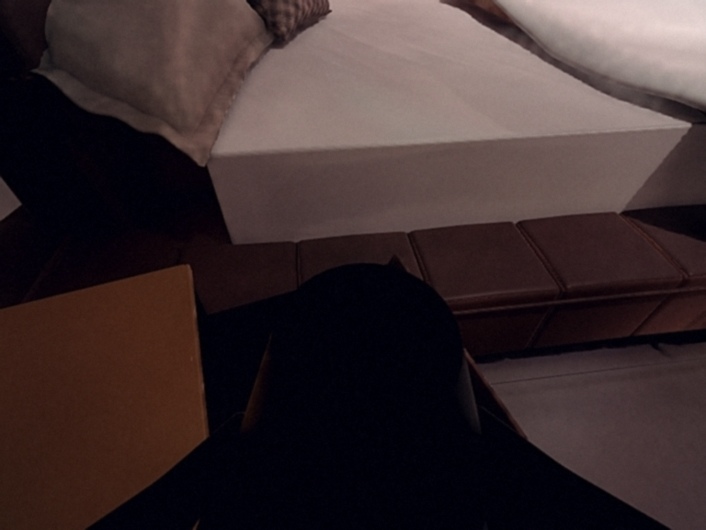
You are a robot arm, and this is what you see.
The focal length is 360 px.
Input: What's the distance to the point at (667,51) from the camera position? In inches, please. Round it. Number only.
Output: 30
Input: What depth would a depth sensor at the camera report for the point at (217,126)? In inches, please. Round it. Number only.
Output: 24
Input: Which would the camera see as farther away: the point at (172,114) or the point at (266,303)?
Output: point at (172,114)
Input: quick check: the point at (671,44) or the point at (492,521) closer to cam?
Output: point at (492,521)
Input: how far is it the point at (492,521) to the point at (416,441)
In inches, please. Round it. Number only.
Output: 3
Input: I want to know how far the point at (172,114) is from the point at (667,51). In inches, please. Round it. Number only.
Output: 38
